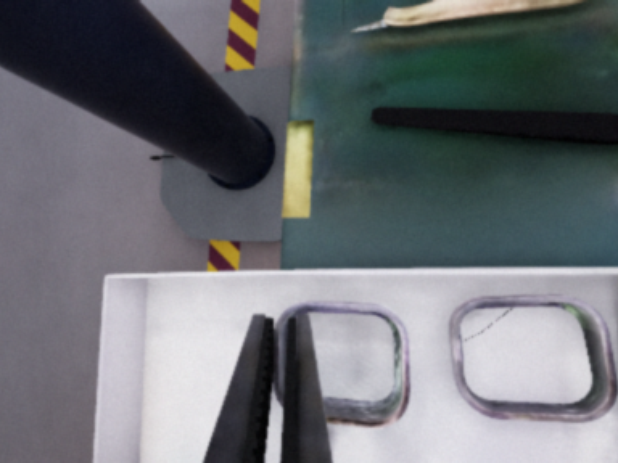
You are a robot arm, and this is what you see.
Input: What depth would a depth sensor at the camera report for the black tweezers at (x=541, y=126)? Report lengths in metres. Number only.
Output: 0.134
Input: Assess if the surface at (x=148, y=439) is at a larger distance from the camera than the surface at (x=284, y=131).
Output: no
Input: Find the distance between the surface at (x=82, y=225) and the camera. Report lengths in metres. Number only.
Output: 1.092
Input: How far is the black tweezers at (x=541, y=126) to the surface at (x=192, y=219)? Report lengths in metres. Number only.
Output: 0.926
Input: Please tell me the depth of the surface at (x=73, y=237) as seen from the camera. Report lengths in metres. Number only.
Output: 1.097
Input: How much is the distance from the surface at (x=284, y=131) to the surface at (x=148, y=439)? Report lengths in metres. Number only.
Output: 0.846
